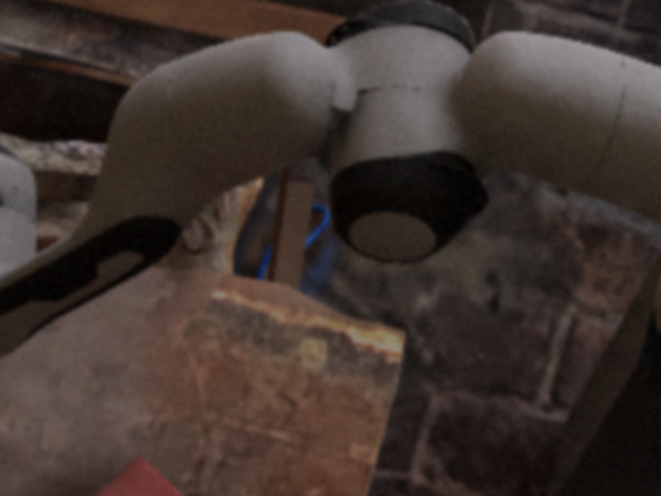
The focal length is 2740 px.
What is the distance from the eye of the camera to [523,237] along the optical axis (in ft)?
10.72

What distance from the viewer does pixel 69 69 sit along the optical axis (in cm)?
253.0

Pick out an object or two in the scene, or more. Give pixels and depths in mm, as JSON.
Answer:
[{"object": "long wooden strip", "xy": [207, 20], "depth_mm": 2524}]

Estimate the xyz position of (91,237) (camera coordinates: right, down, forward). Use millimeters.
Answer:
(-189, -9, 2161)

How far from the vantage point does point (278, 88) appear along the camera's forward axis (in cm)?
207.2

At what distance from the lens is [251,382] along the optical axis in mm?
2417

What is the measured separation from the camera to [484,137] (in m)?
2.06

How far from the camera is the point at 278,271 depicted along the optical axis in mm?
2753

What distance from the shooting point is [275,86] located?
6.797 feet

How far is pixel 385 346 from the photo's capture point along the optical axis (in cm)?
242.3
